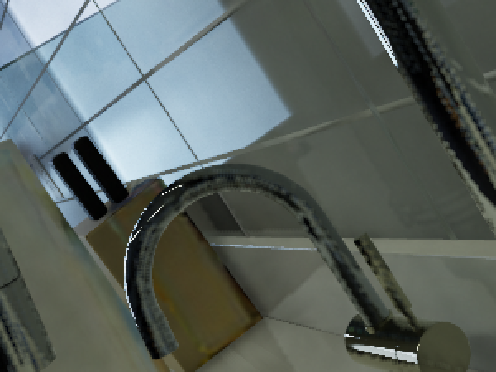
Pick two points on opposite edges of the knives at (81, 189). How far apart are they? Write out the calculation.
True span ≈ 8.8 cm
Edge pixels: (55, 155), (102, 217)
Apparent span = √((102 - 55)² + (217 - 155)²) = 78 px
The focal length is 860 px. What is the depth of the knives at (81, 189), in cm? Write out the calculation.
Depth = focal length × true span / apparent span = 860 × 8.8 / 78 = 97.0 cm
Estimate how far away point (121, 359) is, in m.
0.740
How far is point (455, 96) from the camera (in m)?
0.331
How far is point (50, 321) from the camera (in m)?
0.711
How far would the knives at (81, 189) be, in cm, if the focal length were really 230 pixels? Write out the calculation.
Depth = focal length × true span / apparent span = 230 × 8.8 / 78 = 25.9 cm
